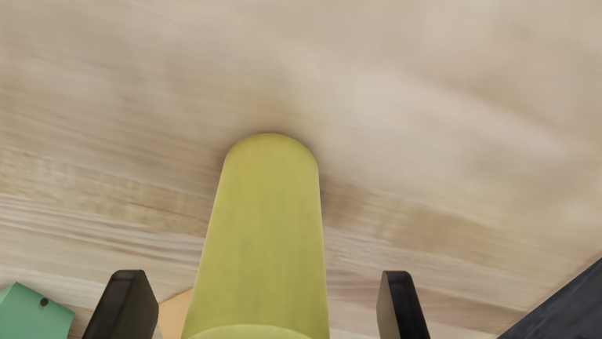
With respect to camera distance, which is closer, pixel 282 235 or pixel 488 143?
pixel 282 235

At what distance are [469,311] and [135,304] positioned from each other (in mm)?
186

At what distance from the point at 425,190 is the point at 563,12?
0.076 m

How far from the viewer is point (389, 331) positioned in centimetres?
9.5

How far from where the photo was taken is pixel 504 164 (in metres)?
0.151

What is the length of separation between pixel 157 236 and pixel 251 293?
0.103 metres

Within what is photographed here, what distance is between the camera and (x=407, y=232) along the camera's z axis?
0.176m

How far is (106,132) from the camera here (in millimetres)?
142

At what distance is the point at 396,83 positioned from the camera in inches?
5.13

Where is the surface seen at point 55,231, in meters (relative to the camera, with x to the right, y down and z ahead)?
(-0.112, 0.028, 0.175)

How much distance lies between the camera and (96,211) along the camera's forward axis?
0.167m

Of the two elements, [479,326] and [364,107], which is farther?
[479,326]

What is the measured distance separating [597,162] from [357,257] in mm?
106

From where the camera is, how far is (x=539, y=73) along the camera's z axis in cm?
12.8

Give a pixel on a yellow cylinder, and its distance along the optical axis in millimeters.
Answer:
(287,283), 94 millimeters

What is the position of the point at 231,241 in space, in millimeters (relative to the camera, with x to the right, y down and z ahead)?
(-19, 19, 104)

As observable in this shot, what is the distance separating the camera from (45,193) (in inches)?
6.34

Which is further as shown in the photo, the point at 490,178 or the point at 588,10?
the point at 490,178
